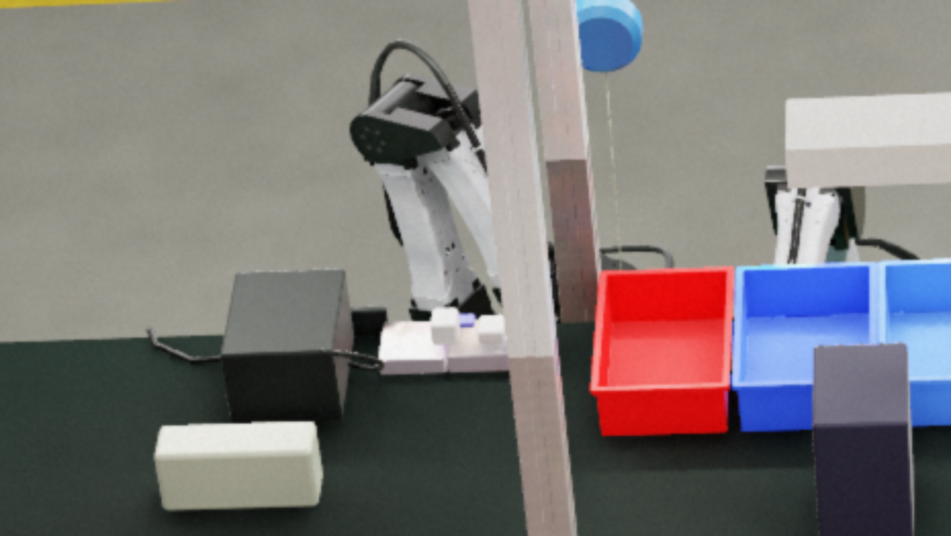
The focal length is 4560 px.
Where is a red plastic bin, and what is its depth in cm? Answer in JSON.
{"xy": [657, 338], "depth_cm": 440.3}
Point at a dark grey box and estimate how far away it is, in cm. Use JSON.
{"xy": [258, 322], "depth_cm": 434.5}
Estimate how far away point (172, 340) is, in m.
4.479
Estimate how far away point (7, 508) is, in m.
4.294
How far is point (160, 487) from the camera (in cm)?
424.9
